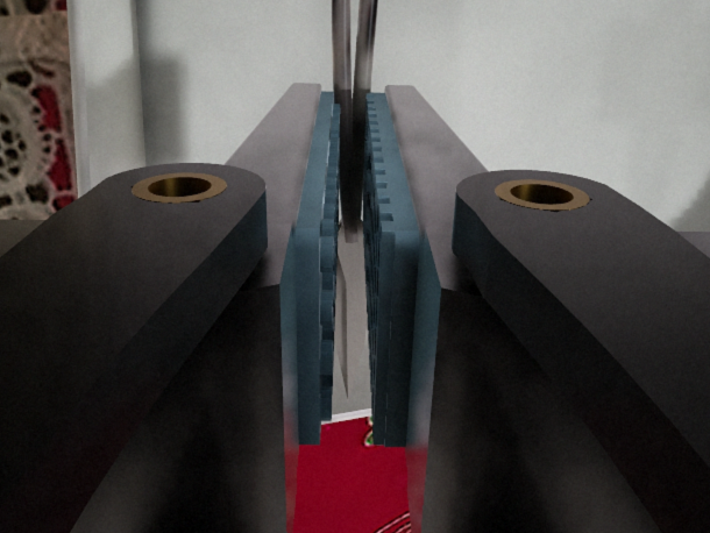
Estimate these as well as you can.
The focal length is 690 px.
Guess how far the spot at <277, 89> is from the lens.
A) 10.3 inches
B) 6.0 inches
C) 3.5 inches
B) 6.0 inches
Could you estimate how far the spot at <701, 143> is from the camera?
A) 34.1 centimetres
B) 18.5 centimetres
B) 18.5 centimetres
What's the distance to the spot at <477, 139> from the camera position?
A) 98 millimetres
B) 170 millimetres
B) 170 millimetres
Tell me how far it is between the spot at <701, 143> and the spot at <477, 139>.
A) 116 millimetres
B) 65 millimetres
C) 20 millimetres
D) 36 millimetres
B) 65 millimetres
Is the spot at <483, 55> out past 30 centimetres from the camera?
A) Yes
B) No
B) No
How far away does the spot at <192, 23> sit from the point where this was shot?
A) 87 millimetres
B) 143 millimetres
B) 143 millimetres
